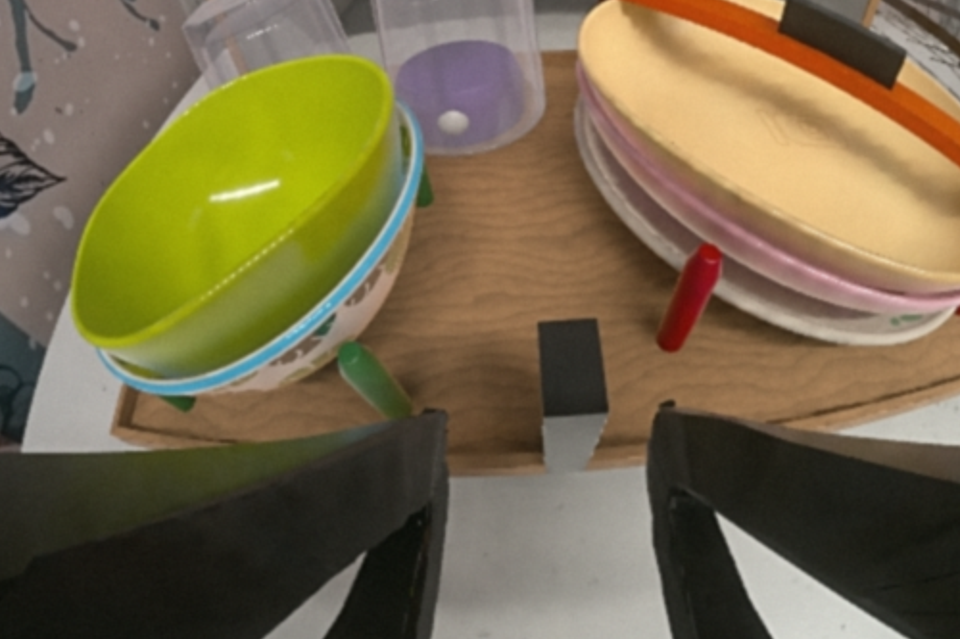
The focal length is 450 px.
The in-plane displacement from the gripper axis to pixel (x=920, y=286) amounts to 9.9 centimeters to the right and 2.2 centimeters up.
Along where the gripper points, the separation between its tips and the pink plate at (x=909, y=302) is 2.7 centimeters.
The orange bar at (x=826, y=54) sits 12.6 centimeters from the camera.
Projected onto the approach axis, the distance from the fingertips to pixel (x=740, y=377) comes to 6.5 centimeters.
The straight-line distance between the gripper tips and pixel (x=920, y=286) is 10.4 centimeters.
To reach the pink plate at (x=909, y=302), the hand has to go right.
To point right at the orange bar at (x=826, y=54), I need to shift 10.9 centimeters to the right and 9.9 centimeters up.
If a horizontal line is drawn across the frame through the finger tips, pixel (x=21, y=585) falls below it.
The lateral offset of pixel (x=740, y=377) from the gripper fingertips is 6.6 centimeters to the right.
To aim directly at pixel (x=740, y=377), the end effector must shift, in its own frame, down.
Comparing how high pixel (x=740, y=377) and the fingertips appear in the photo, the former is higher.
